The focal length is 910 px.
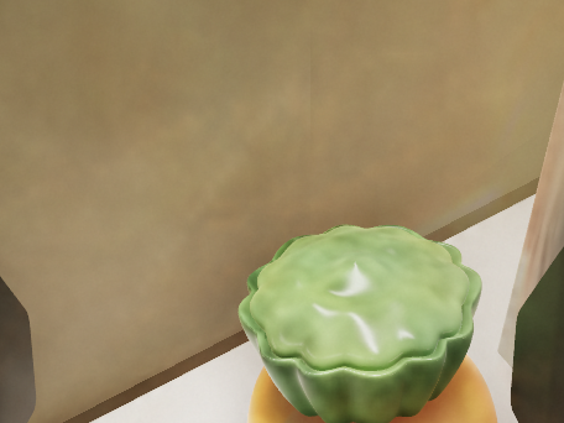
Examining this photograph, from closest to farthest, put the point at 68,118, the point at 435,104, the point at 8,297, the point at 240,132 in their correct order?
the point at 8,297, the point at 68,118, the point at 240,132, the point at 435,104

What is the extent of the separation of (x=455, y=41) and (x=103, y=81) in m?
0.067

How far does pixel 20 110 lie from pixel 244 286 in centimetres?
6.1

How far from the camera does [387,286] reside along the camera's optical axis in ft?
0.382

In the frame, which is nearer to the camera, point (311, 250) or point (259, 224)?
point (311, 250)

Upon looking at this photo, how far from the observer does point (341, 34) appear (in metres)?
0.143

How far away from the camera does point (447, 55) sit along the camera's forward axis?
161mm

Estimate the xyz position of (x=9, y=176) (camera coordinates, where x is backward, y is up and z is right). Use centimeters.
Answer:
(-12.3, 0.5, -3.7)

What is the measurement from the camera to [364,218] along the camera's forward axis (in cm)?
17.5

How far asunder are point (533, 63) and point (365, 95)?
4.2 cm

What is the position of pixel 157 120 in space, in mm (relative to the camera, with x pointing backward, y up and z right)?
(-132, 13, -18)

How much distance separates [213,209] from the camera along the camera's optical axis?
0.491 ft

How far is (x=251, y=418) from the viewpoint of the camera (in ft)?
0.438

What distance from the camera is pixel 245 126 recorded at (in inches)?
5.63

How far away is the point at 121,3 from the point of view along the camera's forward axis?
0.117 metres

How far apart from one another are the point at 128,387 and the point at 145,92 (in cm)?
6.1

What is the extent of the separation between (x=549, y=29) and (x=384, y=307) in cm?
8.5

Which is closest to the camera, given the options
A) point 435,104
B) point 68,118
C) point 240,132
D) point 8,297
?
point 8,297

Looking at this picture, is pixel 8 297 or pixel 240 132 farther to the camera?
pixel 240 132

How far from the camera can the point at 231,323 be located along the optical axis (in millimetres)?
171

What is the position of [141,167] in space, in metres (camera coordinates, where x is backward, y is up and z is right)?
(-0.136, 0.007, -0.021)

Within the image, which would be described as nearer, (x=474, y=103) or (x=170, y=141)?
(x=170, y=141)
